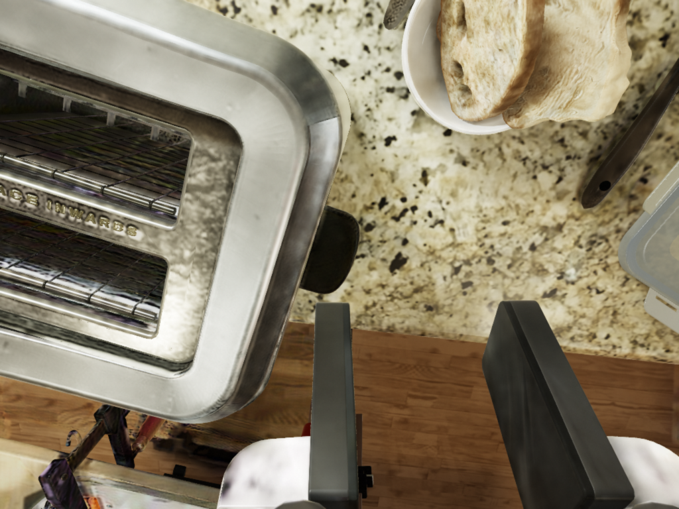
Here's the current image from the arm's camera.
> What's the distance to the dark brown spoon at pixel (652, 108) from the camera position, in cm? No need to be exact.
31 centimetres
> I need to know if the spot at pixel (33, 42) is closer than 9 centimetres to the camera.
no
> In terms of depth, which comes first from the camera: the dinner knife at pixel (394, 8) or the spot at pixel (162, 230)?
the spot at pixel (162, 230)
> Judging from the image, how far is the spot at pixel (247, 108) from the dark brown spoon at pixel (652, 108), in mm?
315 millimetres
